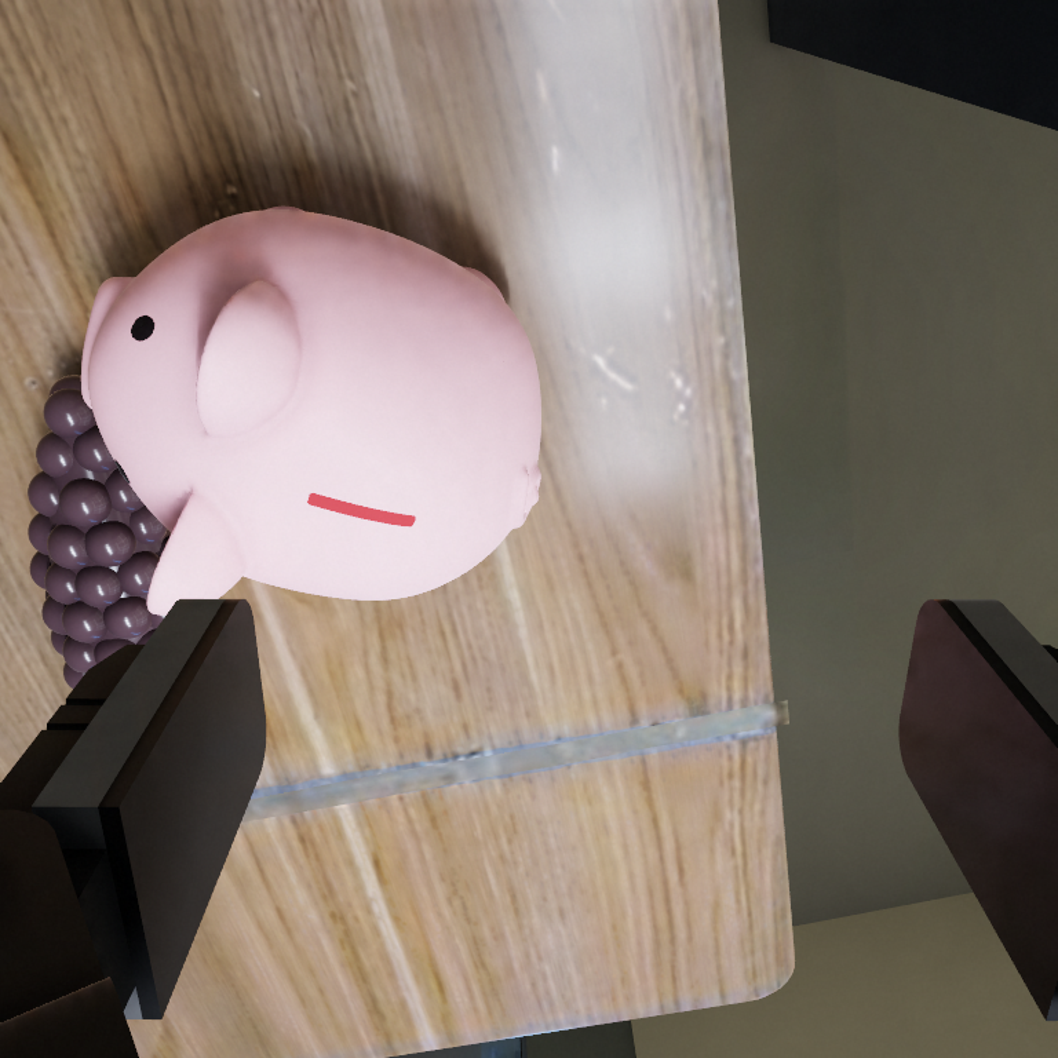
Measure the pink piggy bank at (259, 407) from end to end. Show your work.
True size: about 13.2 cm
Edges: (95, 419), (539, 389)
Size in pixels = sqrt((539 - 95)^2 + (419 - 389)^2) = 445 px
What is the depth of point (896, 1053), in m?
1.650
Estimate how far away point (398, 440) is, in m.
0.282
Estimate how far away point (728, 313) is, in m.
0.385
